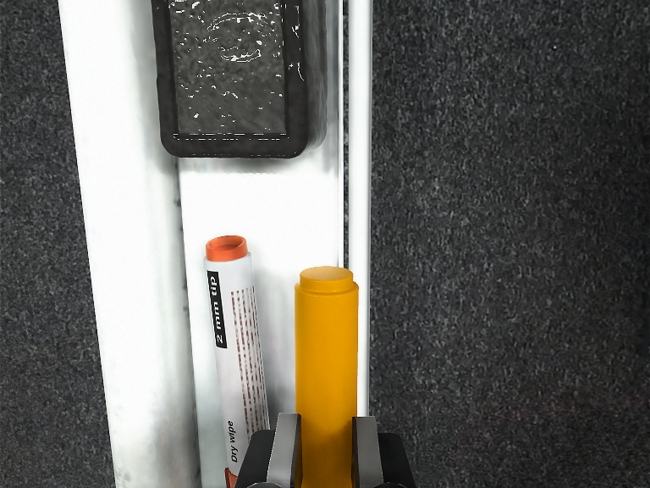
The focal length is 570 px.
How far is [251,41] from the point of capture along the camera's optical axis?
0.563ft

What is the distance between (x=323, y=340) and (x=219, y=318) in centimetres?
5.8

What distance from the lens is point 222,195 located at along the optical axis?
0.715 ft

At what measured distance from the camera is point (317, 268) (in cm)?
17.8

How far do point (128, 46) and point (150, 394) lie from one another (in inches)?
5.07

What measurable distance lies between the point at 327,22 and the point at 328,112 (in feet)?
0.097

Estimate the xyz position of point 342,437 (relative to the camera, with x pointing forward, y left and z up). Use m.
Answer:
(0.178, -0.005, -0.060)

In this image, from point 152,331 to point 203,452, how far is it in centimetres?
6.6

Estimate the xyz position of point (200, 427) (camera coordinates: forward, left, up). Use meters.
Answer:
(0.247, 0.054, -0.079)

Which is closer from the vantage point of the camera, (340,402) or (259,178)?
(340,402)

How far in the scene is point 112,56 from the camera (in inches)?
7.52

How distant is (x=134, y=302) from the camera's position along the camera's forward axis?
8.37 inches

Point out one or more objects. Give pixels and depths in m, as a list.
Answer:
- yellow-orange marker (322, 308): 0.167 m
- white marker (238, 276): 0.208 m

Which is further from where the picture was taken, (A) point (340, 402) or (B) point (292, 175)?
(B) point (292, 175)

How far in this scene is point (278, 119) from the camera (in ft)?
0.577

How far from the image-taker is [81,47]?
0.620ft

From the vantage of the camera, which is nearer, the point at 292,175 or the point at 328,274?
the point at 328,274

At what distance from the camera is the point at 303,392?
6.93 inches
